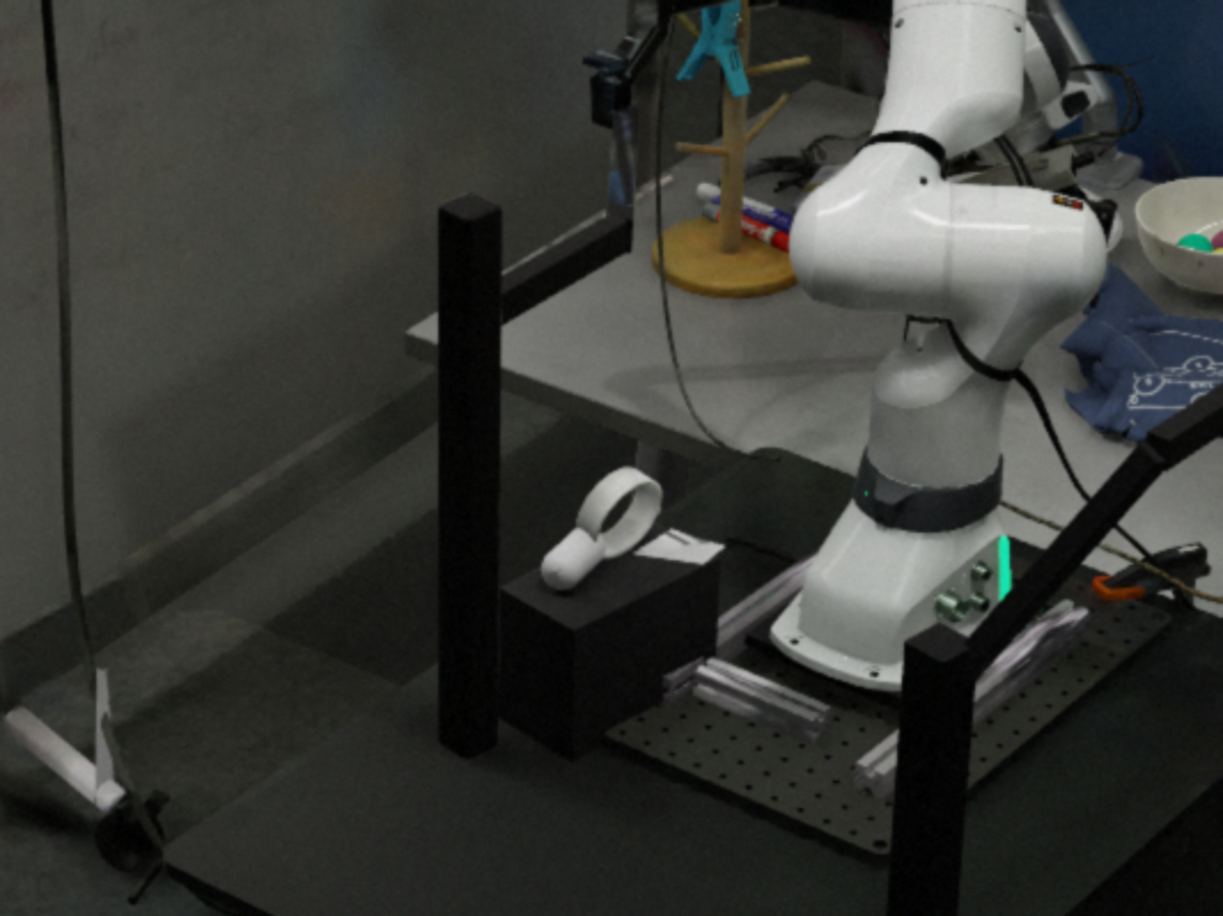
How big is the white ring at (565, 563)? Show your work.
Actual span ≈ 11.6 cm
Opposite edges: (565, 589), (644, 475)
Span in pixels = √((644 − 565)² + (589 − 475)²) = 139 px
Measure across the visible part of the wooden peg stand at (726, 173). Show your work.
Actual span ≈ 20.4 cm
Opposite edges: (723, 98), (731, 298)
Span in pixels = √((731 − 723)² + (298 − 98)²) = 200 px
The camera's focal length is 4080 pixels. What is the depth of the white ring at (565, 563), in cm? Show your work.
Depth = focal length × actual span / span in pixels = 4080 × 11.6 / 139 = 340.5 cm
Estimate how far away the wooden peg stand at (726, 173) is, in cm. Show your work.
Depth = focal length × actual span / span in pixels = 4080 × 20.4 / 200 = 416.2 cm
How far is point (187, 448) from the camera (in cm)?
484.3
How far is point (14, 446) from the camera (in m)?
4.572
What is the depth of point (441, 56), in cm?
503.0
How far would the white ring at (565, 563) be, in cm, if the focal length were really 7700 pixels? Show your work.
Depth = focal length × actual span / span in pixels = 7700 × 11.6 / 139 = 642.6 cm
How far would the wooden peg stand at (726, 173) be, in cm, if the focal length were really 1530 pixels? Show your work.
Depth = focal length × actual span / span in pixels = 1530 × 20.4 / 200 = 156.1 cm
